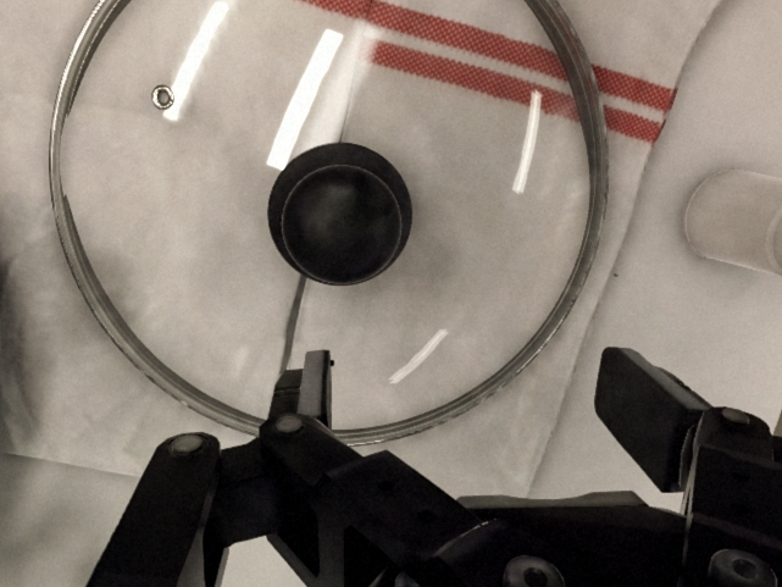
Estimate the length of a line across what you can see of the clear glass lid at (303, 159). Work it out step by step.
Actual size: about 24.1 cm
Edges: (50, 133), (608, 191)
Size in pixels = sqrt((608 - 50)^2 + (191 - 133)^2) = 561 px
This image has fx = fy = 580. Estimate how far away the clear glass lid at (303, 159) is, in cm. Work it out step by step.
Distance = focal length * actual size / size in pixels = 580 * 24.1 / 561 = 24.9 cm
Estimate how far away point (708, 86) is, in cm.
26.8
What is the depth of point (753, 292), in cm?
30.5
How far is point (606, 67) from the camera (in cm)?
25.6
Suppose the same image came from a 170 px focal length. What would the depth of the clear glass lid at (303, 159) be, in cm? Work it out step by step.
Distance = focal length * actual size / size in pixels = 170 * 24.1 / 561 = 7.3 cm
